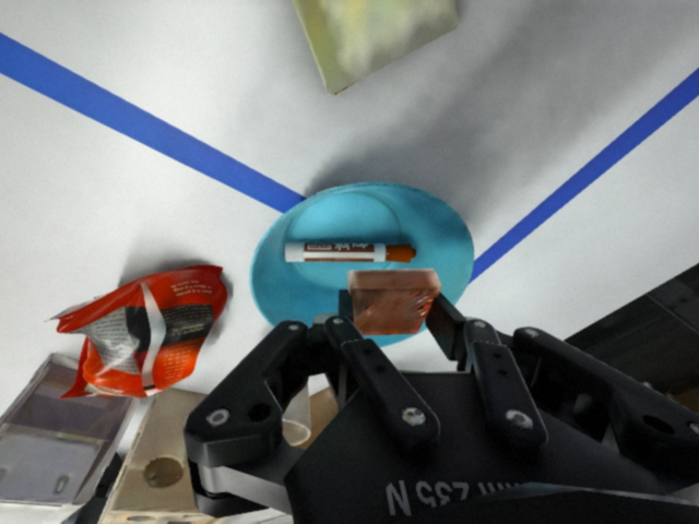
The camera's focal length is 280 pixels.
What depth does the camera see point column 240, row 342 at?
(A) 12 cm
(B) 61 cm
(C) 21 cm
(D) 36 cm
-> (D)
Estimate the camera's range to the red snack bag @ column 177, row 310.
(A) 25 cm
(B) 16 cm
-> (A)
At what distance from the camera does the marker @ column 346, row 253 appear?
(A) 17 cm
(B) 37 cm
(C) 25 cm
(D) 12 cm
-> (C)
